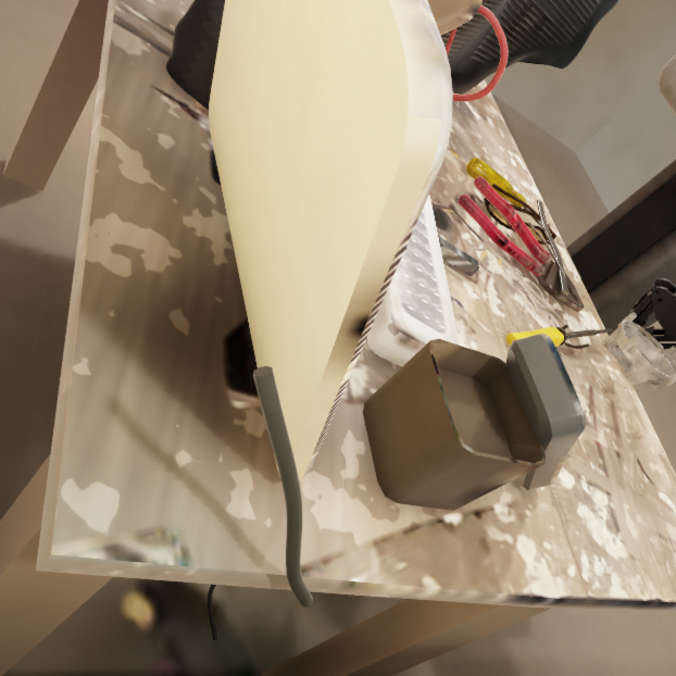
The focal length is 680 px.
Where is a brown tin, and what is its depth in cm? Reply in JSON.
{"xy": [446, 441], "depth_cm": 42.7}
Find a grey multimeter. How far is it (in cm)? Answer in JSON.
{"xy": [549, 401], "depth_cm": 45.7}
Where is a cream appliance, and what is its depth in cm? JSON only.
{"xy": [367, 163], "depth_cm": 22.3}
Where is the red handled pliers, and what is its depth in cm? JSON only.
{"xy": [552, 286], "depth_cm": 85.5}
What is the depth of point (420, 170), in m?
0.197
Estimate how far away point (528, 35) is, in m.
0.902
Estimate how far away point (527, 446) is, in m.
0.484
